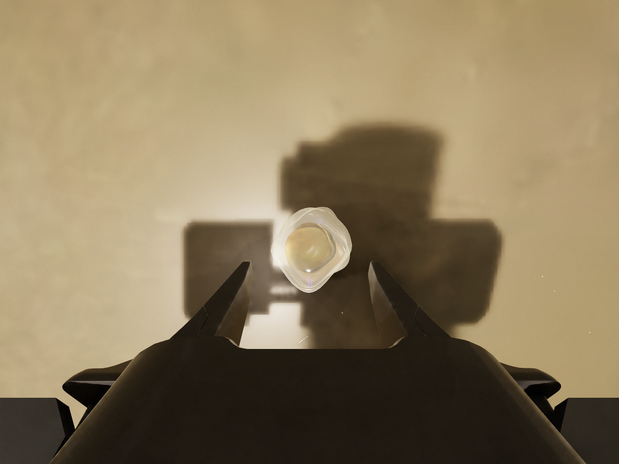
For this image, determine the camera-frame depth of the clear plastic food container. 144 mm
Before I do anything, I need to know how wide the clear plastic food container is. 44 mm
